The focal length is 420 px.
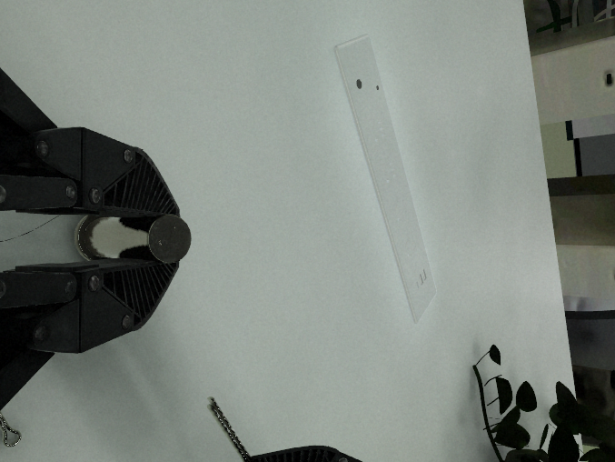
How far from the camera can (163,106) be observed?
23.8 cm

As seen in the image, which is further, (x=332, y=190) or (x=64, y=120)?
(x=332, y=190)

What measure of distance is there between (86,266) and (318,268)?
0.730ft

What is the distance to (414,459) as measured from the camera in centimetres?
46.1

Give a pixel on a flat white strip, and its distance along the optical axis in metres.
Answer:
(396, 193), 0.425 metres

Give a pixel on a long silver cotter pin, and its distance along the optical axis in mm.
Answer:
[223,418], 187 mm

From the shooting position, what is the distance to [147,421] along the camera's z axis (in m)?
0.231

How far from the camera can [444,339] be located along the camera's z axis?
1.703 feet

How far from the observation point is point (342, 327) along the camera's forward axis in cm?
36.3

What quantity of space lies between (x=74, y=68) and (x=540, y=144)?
0.888 meters

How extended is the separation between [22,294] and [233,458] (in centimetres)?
22.1

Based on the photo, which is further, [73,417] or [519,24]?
[519,24]

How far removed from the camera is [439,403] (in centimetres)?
50.7

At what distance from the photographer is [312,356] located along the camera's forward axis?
33.4cm

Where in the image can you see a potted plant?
[509,430]

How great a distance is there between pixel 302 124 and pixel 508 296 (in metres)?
0.546

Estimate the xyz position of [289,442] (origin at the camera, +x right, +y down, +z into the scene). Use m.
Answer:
(-0.013, 0.157, 0.314)

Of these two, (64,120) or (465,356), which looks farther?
(465,356)

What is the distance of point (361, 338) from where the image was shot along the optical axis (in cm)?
38.4

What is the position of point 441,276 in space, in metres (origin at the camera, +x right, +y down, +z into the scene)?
(0.163, 0.056, 0.513)
